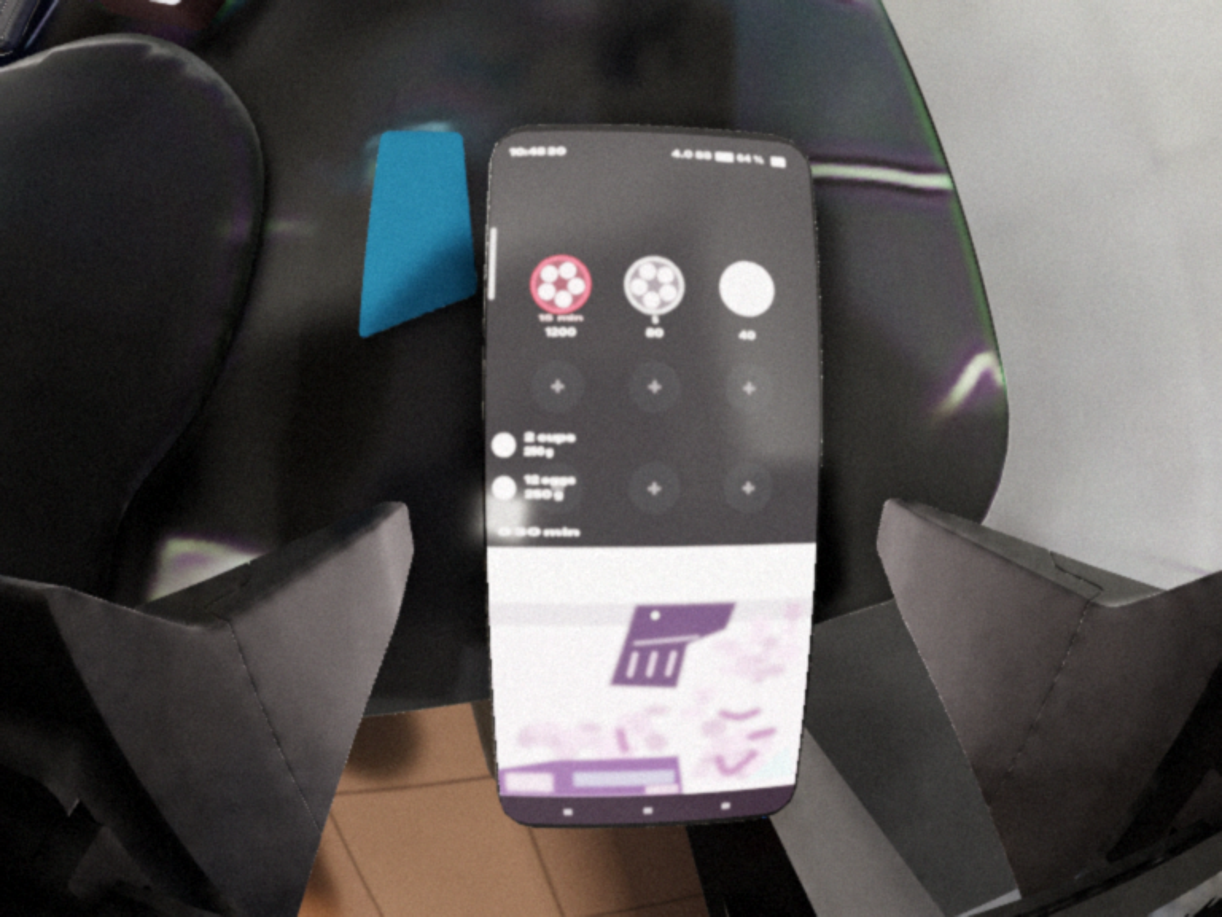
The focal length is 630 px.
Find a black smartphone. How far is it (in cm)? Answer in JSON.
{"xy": [715, 336], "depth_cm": 12.7}
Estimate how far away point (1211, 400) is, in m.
0.302
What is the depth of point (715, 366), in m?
0.127
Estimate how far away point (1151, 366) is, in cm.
35.9
